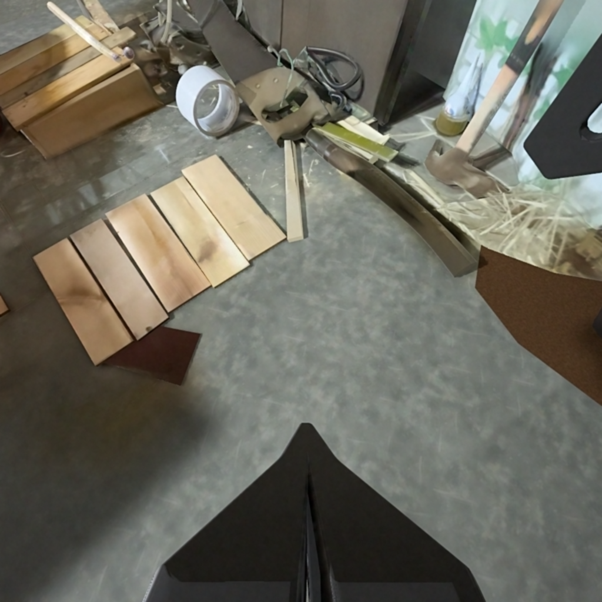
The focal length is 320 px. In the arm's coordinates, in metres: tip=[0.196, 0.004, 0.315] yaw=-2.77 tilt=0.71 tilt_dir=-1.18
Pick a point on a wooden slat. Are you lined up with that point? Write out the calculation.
Wooden slat: pixel (125, 297)
Where the gripper would land if lowered vertically: (305, 447)
Error right in the image ≈ -0.252 m
Error up in the image ≈ 0.191 m
Image right, in the arm's axes = (cos(yaw), sin(yaw)) = (cos(-2.77), sin(-2.77)) = (-0.932, -0.363)
Image up, in the arm's axes = (-sin(yaw), cos(yaw)) = (0.363, -0.932)
Move = error right × image right + error up × image up = -0.252 × (-0.932, -0.363) + 0.191 × (0.363, -0.932) = (0.304, -0.087) m
New position = tip + move = (0.196, 0.004) + (0.304, -0.087) = (0.500, -0.083) m
Distance to move = √(0.304² + (-0.087)²) = 0.316 m
Lined up (within 0.02 m)? 0.316 ≥ 0.02, so no
